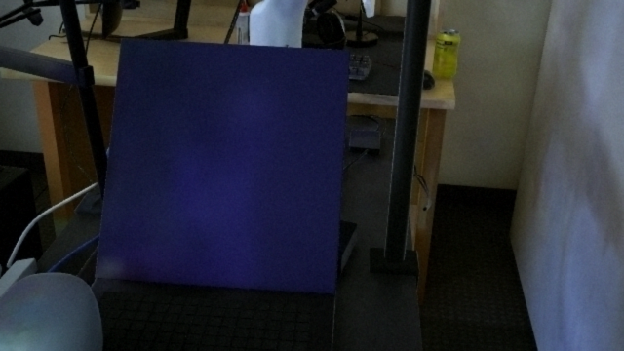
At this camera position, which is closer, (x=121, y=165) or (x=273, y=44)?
(x=121, y=165)

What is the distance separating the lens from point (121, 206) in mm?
1043

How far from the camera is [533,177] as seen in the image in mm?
2310

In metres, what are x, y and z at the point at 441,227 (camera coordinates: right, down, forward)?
(0.500, 0.202, 2.709)

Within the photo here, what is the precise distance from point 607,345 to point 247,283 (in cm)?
86.8

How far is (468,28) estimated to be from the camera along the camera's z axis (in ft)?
8.38

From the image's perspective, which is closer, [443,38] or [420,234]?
[443,38]

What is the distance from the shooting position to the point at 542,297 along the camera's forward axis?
6.748 ft

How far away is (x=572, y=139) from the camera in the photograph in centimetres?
187.6

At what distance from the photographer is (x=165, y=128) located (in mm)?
1059

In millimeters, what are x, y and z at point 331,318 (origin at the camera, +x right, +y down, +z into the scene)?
(28, 197, 964)

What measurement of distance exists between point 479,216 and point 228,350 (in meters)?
2.05

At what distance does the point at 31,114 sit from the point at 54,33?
0.38 meters

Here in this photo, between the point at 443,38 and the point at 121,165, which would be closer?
the point at 121,165

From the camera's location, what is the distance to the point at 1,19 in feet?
4.41

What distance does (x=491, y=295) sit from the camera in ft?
7.60

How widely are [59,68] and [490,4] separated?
1749mm
